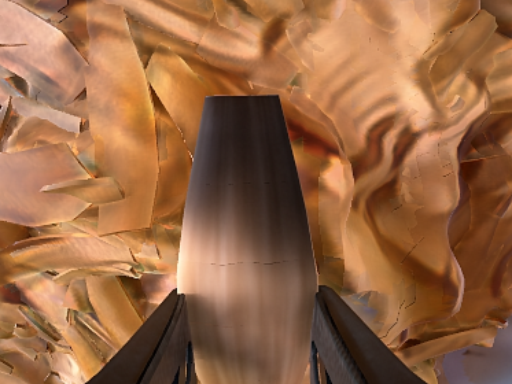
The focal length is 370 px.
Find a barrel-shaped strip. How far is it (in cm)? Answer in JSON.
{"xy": [251, 248], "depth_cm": 8.2}
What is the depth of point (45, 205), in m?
0.10
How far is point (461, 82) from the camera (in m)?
0.12
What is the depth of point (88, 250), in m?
0.13
